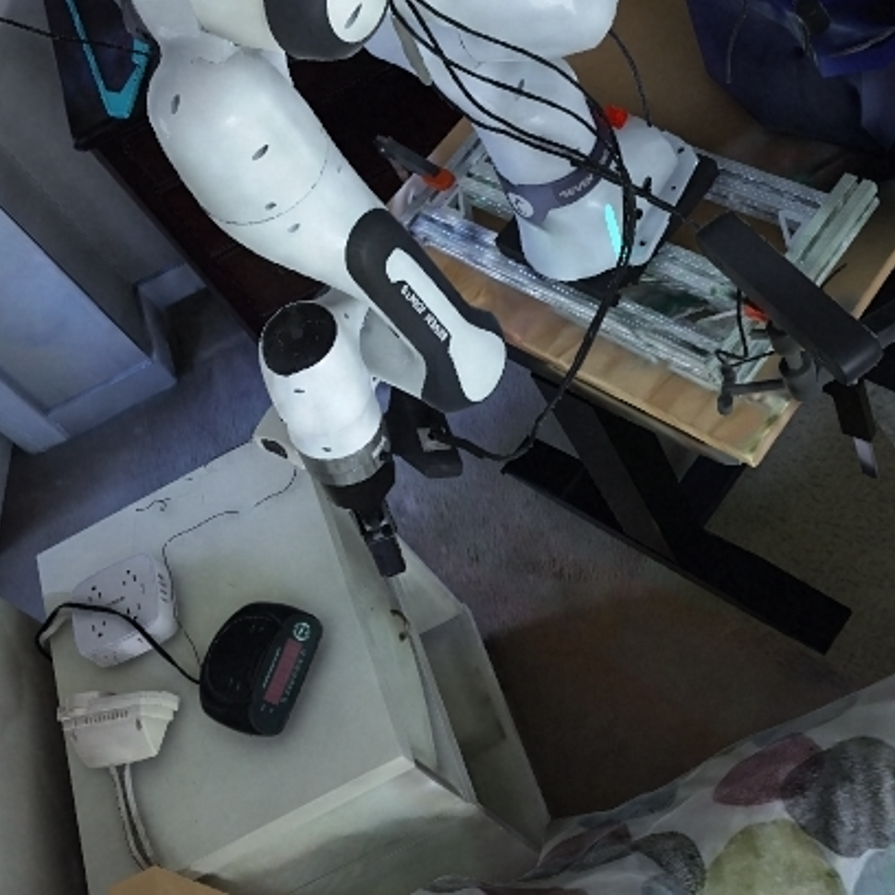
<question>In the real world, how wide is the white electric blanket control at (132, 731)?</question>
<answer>0.11m</answer>
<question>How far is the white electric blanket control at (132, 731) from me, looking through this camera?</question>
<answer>1.33m</answer>
